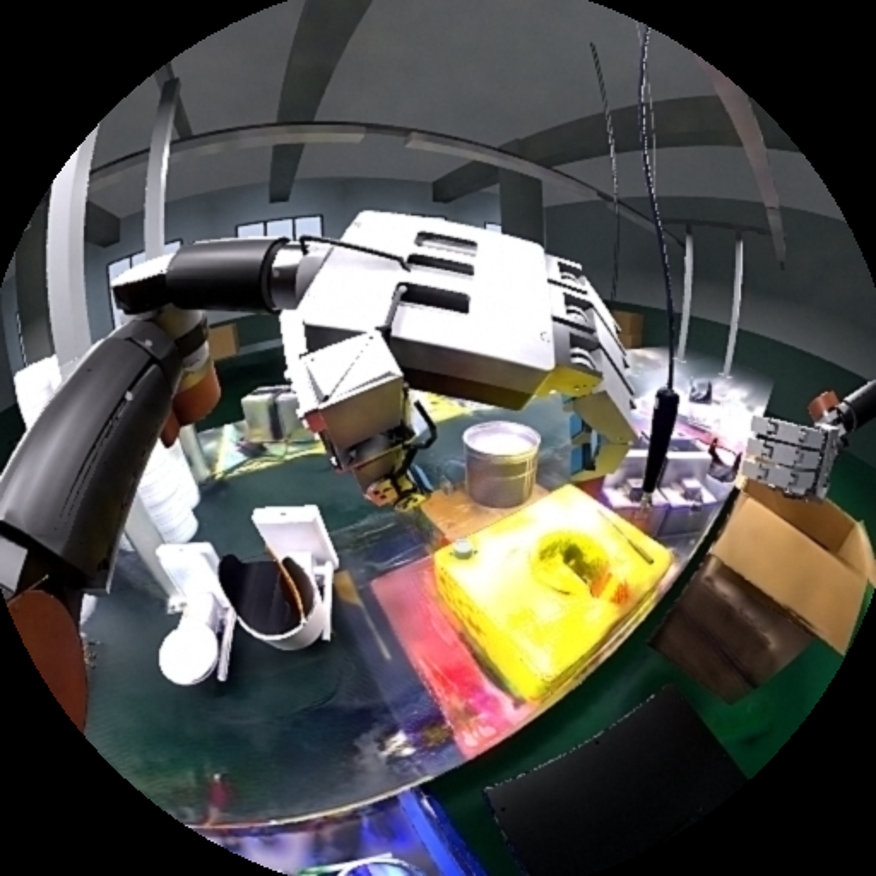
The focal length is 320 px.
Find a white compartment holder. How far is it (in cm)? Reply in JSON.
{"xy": [692, 473], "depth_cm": 47.9}
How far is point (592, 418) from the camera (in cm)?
15.9
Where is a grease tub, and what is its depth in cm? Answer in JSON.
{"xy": [512, 449], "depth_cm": 55.6}
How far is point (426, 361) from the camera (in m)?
0.131
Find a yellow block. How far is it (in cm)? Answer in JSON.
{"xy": [512, 560], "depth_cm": 38.7}
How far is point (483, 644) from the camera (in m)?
0.337
